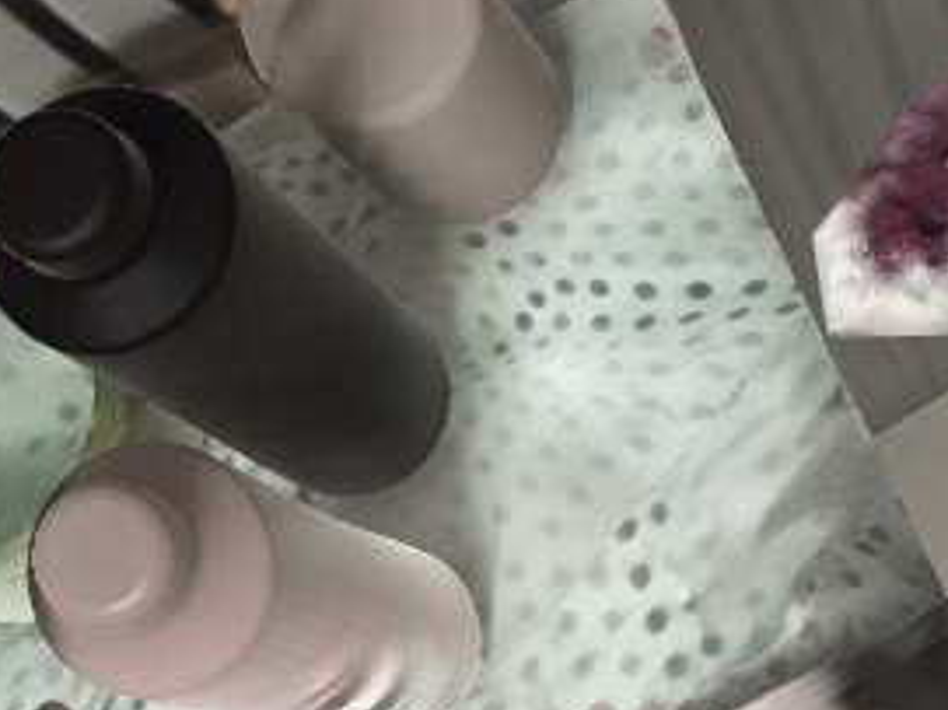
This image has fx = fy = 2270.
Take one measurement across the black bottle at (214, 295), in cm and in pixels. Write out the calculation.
Physical span ≈ 4.5 cm
Endpoints: (129, 391), (294, 206)
Apparent span = √((294 − 129)² + (391 − 206)²) = 248 px
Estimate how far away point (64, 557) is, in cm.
36.7
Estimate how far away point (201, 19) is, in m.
0.519
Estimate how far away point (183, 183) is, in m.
0.374
